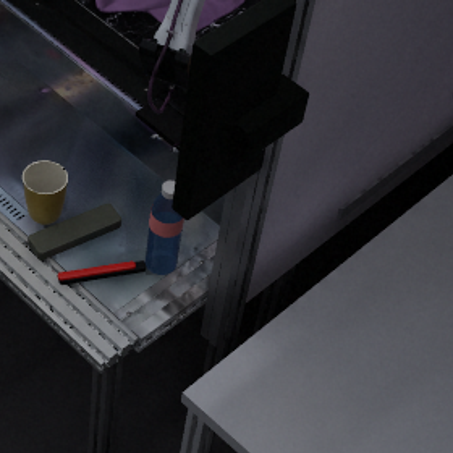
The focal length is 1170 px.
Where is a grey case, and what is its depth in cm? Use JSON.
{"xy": [55, 243], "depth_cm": 214.7}
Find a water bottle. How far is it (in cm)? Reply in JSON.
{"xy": [170, 225], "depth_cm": 203.2}
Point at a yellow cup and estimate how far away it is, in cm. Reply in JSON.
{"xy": [44, 188], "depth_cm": 221.2}
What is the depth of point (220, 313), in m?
2.12
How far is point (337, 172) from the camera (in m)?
2.18
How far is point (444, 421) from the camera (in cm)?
202.8
